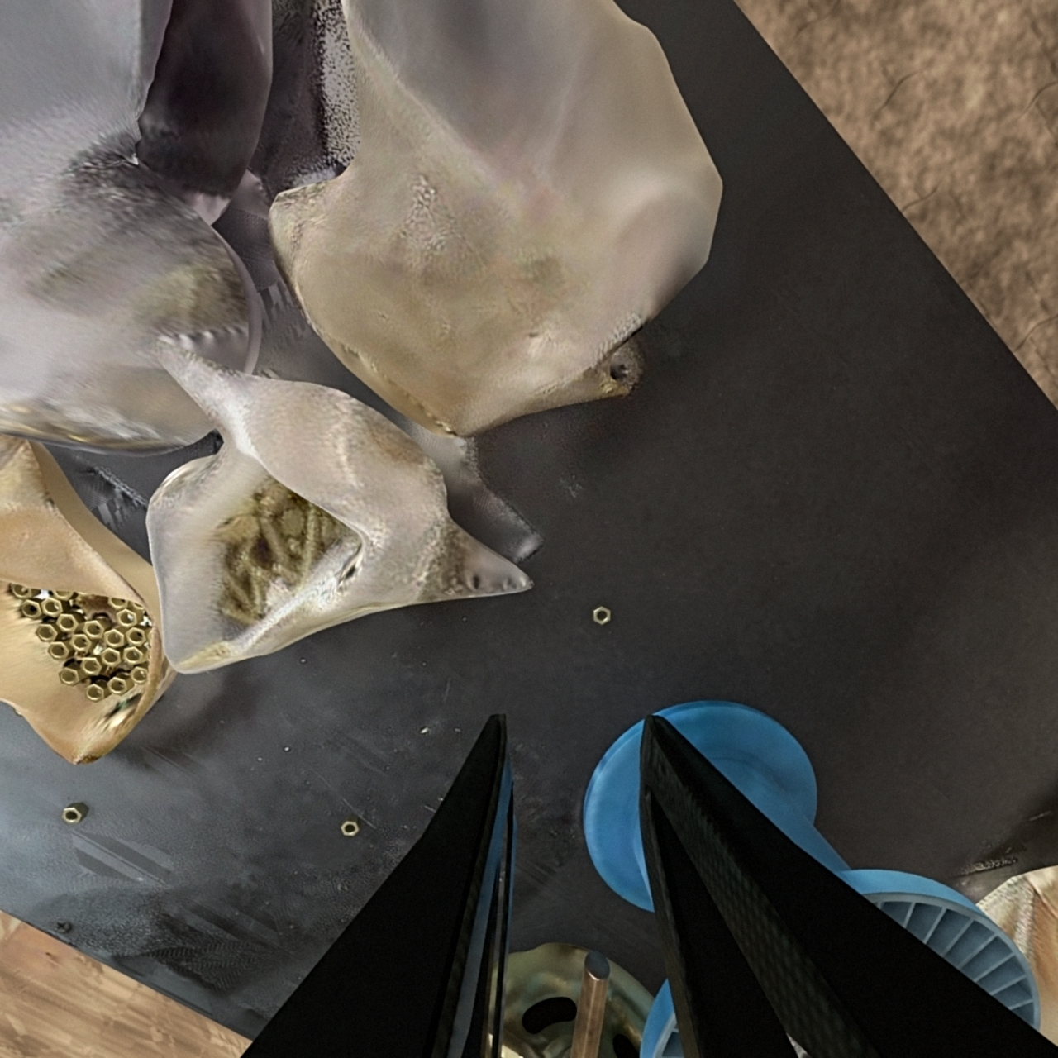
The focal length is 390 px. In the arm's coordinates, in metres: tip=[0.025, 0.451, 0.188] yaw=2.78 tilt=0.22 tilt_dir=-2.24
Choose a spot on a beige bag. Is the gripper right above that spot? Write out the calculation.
Beige bag: at (536, 254)
Going straight down, the gripper lands at: (533, 590)
Error right in the picture ≈ -0.002 m
Error up in the picture ≈ 0.122 m
Picture right, in the arm's axes = (cos(yaw), sin(yaw)) = (cos(2.78), sin(2.78)) = (-0.935, 0.354)
Picture up, in the arm's axes = (-sin(yaw), cos(yaw)) = (-0.354, -0.935)
Move = error right × picture right + error up × picture up = -0.002 × (-0.935, 0.354) + 0.122 × (-0.354, -0.935) = (-0.041, -0.115) m
Goal = tip + move = (0.025, 0.451) + (-0.041, -0.115) = (-0.016, 0.336) m
Length of the move = √((-0.041)² + (-0.115)²) = 0.122 m
Lined up (within 0.02 m)? 0.122 ≥ 0.02, so no
